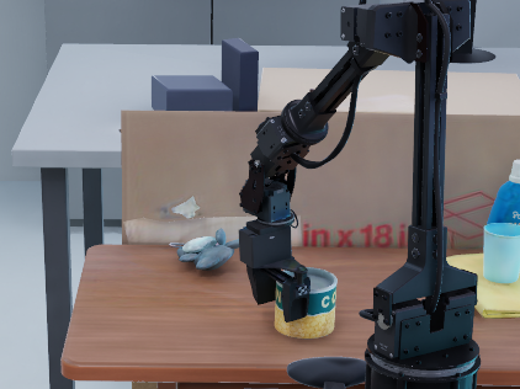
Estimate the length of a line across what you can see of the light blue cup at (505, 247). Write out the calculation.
True size ≈ 7.4 cm
Edge pixels: (504, 282), (506, 222)
Size in pixels = sqrt((506 - 504)^2 + (282 - 222)^2) = 60 px
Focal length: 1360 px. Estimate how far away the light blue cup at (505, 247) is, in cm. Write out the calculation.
Depth = focal length * true size / size in pixels = 1360 * 7.4 / 60 = 167.7 cm
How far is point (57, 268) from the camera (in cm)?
222.6
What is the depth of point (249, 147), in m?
1.672
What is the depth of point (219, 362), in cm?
139.9
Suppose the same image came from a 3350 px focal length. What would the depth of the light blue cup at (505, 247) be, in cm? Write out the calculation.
Depth = focal length * true size / size in pixels = 3350 * 7.4 / 60 = 413.2 cm
